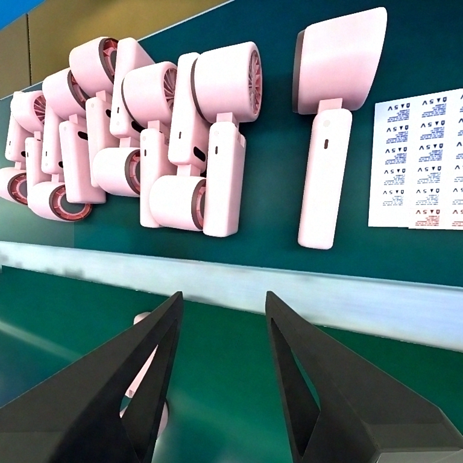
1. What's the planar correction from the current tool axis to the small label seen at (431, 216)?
Right: 17.8 centimetres, up: 3.1 centimetres
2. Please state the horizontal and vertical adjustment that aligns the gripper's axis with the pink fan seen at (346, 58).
Right: 8.6 centimetres, up: 14.3 centimetres
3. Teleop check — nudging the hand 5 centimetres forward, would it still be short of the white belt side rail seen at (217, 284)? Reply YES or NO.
YES
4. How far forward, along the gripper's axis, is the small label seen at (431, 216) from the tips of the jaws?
6.1 centimetres
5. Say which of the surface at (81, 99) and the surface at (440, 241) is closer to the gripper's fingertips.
The surface at (440, 241)
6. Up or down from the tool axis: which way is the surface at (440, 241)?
Up
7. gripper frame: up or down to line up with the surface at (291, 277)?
Down
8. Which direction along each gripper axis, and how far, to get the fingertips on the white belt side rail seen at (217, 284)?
Left: 1.1 centimetres, down: 7.3 centimetres, forward: 10.2 centimetres
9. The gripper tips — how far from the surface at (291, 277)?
11.5 centimetres
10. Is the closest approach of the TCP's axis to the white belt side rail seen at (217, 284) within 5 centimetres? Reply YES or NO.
NO
